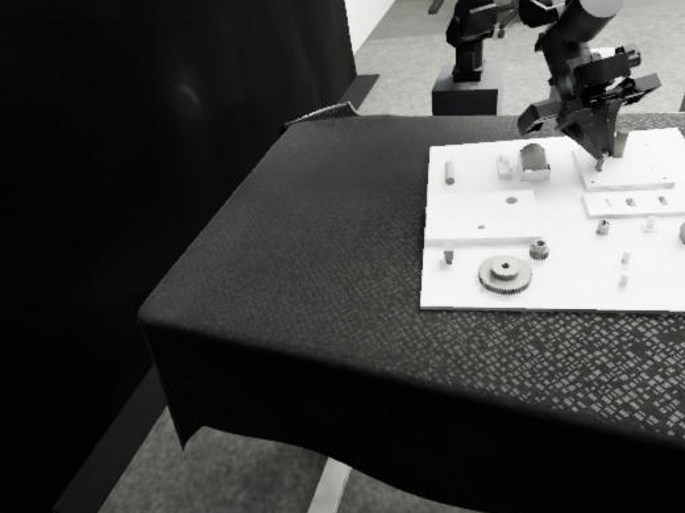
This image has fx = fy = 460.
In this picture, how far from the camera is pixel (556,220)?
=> 65.9 cm
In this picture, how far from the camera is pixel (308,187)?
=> 84.0 cm
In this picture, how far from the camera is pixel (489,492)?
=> 61.2 cm
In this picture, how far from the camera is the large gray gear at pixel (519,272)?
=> 58.6 cm
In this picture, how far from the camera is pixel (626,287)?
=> 55.6 cm
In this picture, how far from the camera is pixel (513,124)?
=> 87.8 cm
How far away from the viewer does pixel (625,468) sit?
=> 47.7 cm
